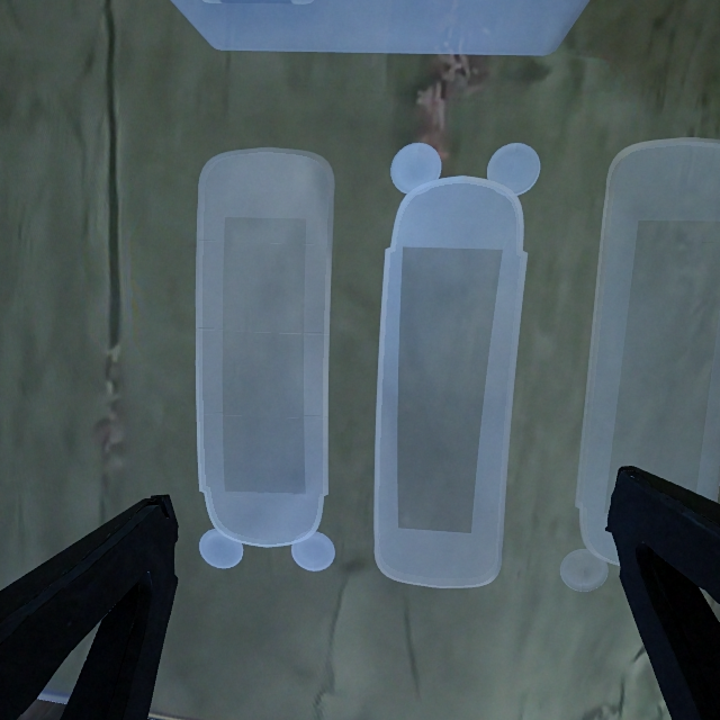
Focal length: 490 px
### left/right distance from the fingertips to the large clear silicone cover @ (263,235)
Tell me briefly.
For the large clear silicone cover @ (263,235): 50 mm left.

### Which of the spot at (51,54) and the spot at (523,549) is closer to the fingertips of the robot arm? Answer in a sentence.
The spot at (523,549), it's closer.

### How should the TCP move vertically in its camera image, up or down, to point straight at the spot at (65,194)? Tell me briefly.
In the picture, up.

